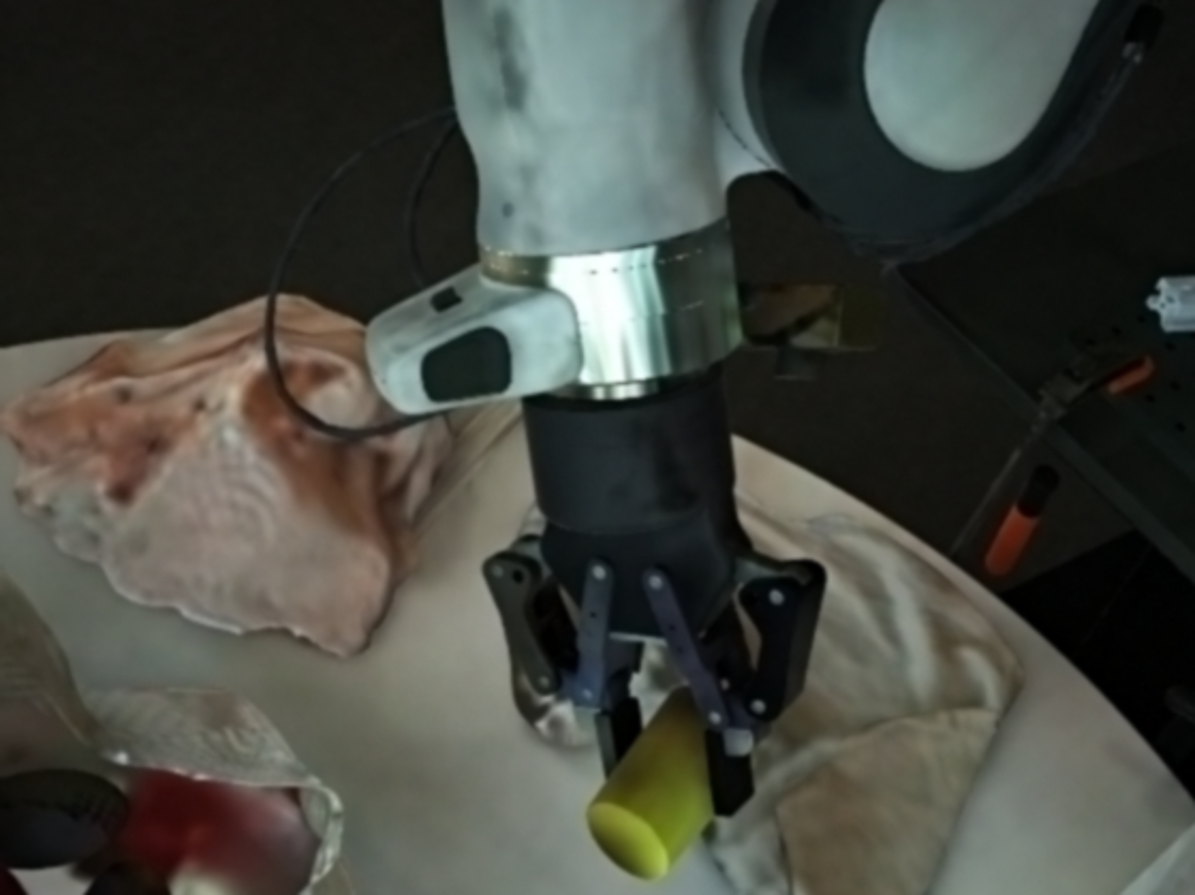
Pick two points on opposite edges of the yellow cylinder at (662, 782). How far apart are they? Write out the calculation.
Physical size ≈ 4.1 cm
Endpoints: (624, 755), (711, 817)
Size in the image = √((711 - 624)² + (817 - 755)²) = 107 px
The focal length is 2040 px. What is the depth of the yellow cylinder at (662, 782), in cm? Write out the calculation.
Distance = focal length × physical size / size in the image = 2040 × 4.1 / 107 = 78.2 cm
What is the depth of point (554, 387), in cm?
69.2
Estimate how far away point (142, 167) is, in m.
2.374
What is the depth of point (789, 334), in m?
0.753
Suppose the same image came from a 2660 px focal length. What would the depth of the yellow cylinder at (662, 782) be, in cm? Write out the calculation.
Distance = focal length × physical size / size in the image = 2660 × 4.1 / 107 = 101.9 cm
